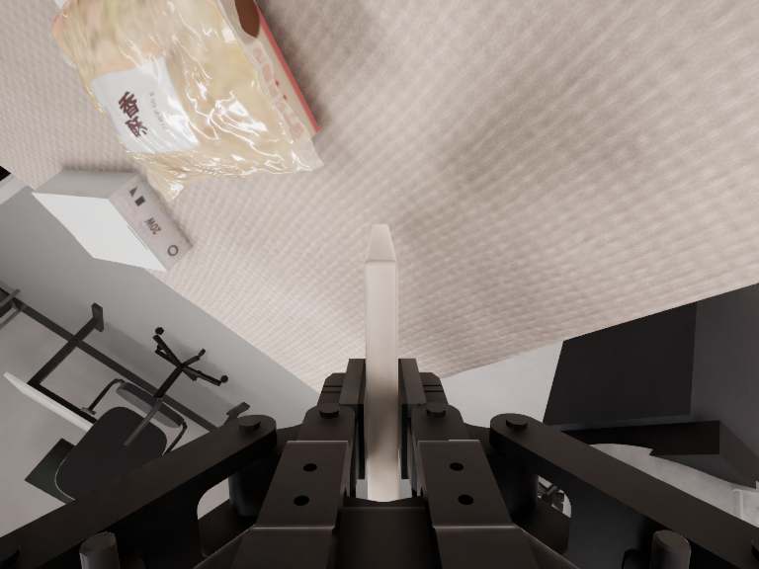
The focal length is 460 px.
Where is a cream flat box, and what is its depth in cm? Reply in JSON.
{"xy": [377, 346], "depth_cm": 12.6}
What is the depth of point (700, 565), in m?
0.071
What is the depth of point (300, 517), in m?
0.070
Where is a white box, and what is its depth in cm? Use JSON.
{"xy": [101, 202], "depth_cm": 41.4}
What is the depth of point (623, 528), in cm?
8.1
